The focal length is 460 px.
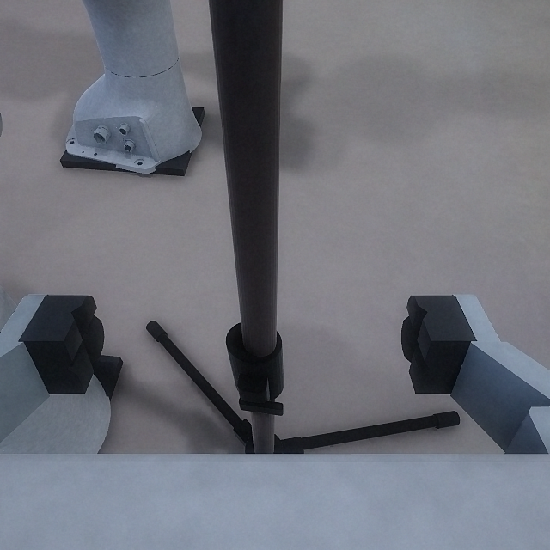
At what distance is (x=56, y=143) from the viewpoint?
79.1 cm

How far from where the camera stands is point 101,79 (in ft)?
2.293

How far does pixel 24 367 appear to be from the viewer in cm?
9.7

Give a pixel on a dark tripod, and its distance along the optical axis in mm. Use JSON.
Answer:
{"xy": [240, 102], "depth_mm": 134}

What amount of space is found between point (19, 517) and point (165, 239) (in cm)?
62.2

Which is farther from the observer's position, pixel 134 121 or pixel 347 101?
pixel 347 101

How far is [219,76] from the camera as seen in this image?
0.435 ft

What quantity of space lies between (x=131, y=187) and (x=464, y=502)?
0.731 meters

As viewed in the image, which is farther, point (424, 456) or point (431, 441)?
point (431, 441)

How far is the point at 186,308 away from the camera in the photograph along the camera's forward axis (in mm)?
590

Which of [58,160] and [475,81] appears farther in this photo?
[475,81]

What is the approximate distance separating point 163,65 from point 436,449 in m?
0.603

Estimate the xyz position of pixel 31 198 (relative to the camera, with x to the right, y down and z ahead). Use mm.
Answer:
(-377, -118, 709)

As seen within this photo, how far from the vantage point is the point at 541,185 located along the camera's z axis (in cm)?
73.5

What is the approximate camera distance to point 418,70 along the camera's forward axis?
3.086ft

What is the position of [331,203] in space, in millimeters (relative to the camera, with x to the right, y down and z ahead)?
(87, -111, 707)

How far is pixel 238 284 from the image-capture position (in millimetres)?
217

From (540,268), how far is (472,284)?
105 millimetres
